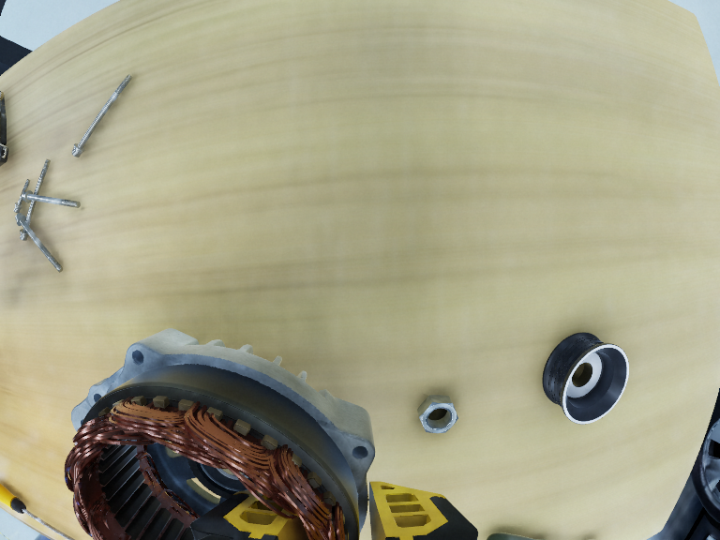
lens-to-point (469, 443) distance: 8.1in.
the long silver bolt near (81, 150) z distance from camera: 7.0in.
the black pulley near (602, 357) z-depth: 7.3in.
